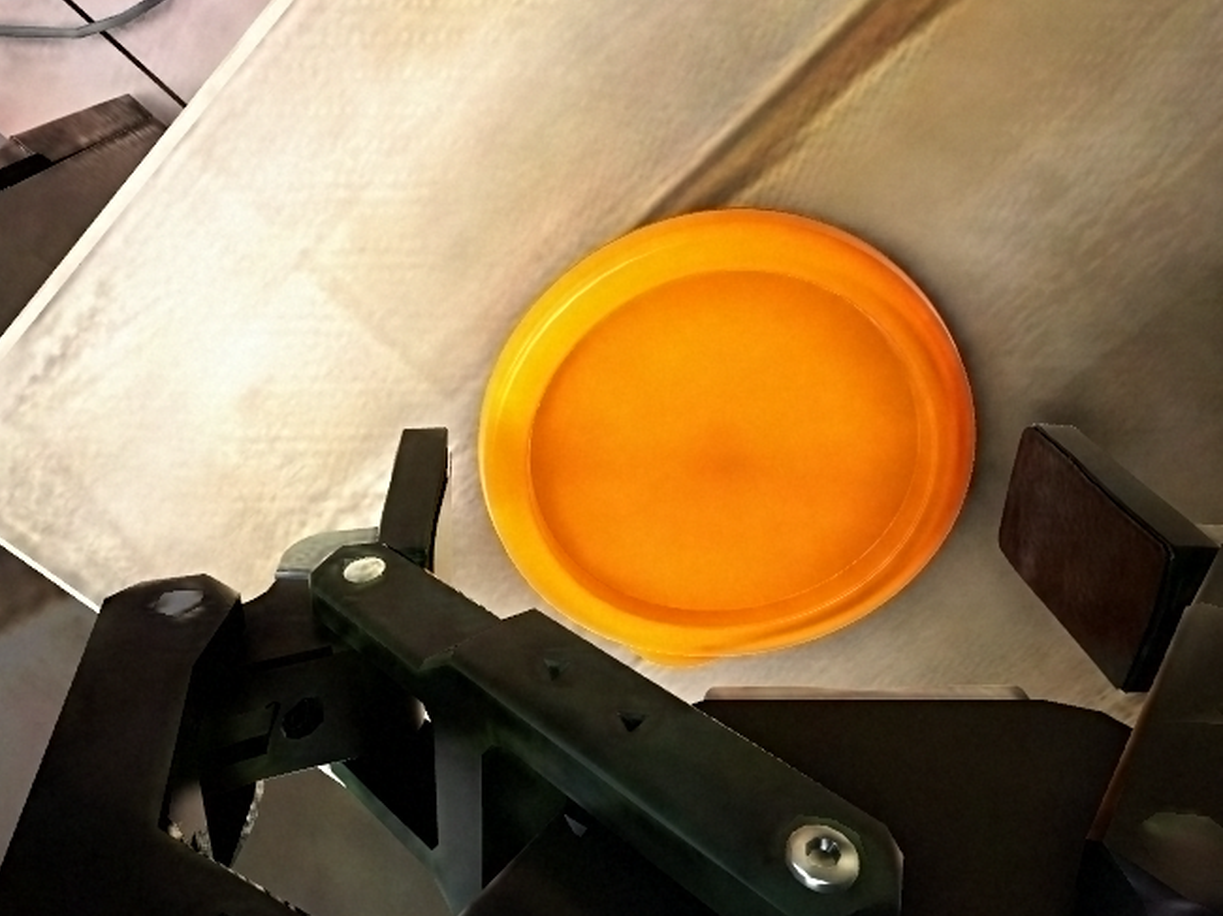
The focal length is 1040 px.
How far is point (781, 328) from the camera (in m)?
0.162
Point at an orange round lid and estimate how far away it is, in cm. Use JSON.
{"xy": [717, 358], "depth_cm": 16.5}
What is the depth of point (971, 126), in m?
0.151
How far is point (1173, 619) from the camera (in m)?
0.124
